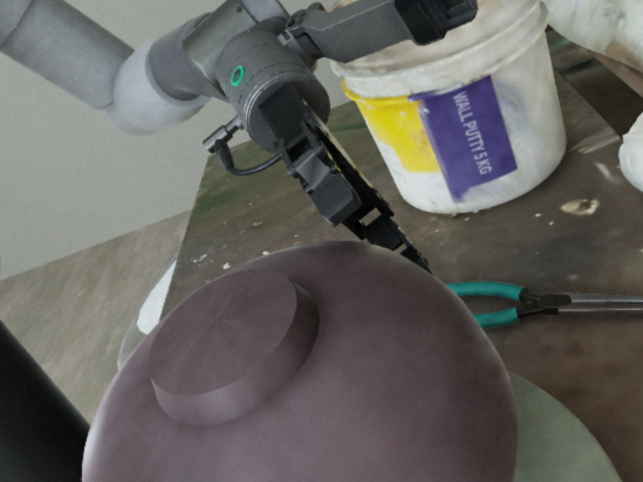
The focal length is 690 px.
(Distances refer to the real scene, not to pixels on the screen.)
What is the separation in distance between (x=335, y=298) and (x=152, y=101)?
465 mm

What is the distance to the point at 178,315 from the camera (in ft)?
0.925

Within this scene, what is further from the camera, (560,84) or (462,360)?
(560,84)

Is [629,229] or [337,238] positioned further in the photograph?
[337,238]

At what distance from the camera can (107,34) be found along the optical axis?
2.463ft

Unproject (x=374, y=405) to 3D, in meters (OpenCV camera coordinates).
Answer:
(0.018, 0.055, 0.233)

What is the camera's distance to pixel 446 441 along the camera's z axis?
23.3 cm

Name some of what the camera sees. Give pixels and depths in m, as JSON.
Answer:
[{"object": "needle nose pliers", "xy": [626, 304], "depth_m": 0.473}]

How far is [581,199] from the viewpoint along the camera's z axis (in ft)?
1.968

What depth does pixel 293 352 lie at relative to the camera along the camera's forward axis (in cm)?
24.8

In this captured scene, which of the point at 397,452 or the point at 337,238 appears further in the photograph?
the point at 337,238

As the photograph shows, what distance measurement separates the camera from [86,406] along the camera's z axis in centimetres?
211.6

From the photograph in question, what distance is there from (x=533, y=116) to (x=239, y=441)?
0.462 m

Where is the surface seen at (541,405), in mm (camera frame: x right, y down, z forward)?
(111, 83, 350)

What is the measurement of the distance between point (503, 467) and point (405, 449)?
0.049 meters

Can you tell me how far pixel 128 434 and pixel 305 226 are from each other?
0.498 meters

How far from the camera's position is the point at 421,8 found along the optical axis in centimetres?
40.3

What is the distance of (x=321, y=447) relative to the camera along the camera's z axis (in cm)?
22.6
